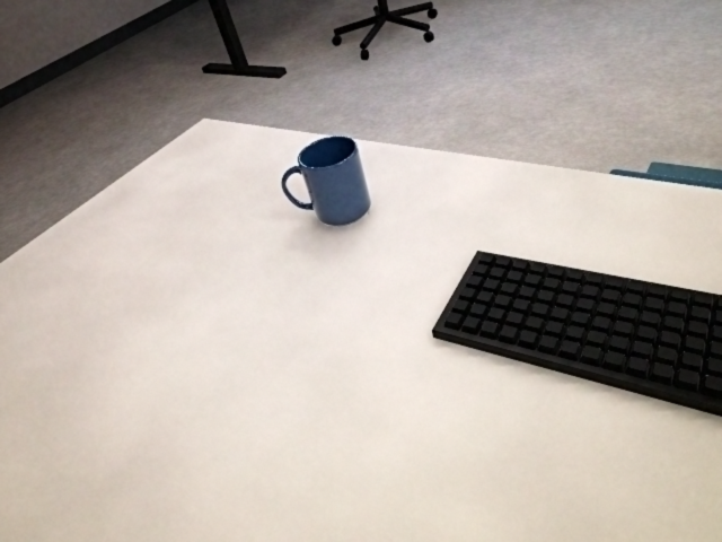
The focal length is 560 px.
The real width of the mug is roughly 0.111 metres.
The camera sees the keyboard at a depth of 0.539 metres.
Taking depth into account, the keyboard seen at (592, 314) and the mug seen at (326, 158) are 0.405 metres apart.
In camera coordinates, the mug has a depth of 0.767 metres.
